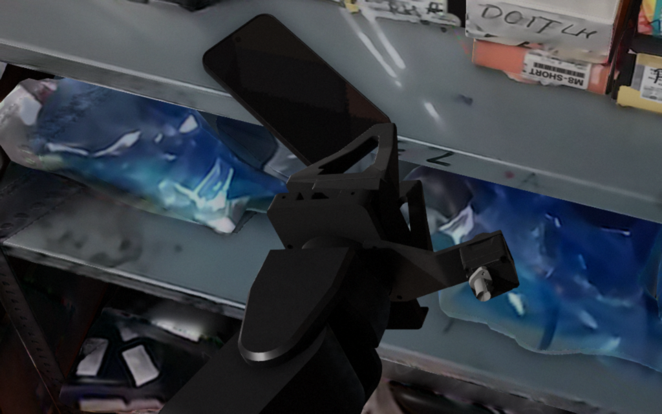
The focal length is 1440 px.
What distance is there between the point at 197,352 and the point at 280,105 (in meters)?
0.730

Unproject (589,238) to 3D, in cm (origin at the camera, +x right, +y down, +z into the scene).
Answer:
(24.6, 3.0, 136.7)

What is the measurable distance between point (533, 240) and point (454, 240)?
2.94 inches

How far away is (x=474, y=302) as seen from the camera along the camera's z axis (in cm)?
139.8

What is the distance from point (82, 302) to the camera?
1.960 m

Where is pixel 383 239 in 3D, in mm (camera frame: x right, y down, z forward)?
(30, 18, 806)

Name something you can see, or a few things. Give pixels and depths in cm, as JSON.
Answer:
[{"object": "black smartphone", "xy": [240, 66], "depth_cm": 113.0}]

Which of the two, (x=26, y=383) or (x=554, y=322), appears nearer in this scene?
(x=554, y=322)

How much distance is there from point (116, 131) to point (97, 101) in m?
0.041

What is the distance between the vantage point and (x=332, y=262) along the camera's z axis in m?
0.781

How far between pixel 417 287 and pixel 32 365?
1.120m

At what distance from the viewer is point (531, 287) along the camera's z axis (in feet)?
4.479

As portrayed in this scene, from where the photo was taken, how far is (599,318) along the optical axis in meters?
1.352

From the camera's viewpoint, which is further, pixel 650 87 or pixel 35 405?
pixel 35 405

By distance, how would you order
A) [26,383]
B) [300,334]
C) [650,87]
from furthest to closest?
[26,383] > [650,87] > [300,334]

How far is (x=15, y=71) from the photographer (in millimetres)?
1597

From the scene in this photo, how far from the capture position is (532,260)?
136.2 centimetres

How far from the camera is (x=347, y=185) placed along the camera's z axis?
81.5cm
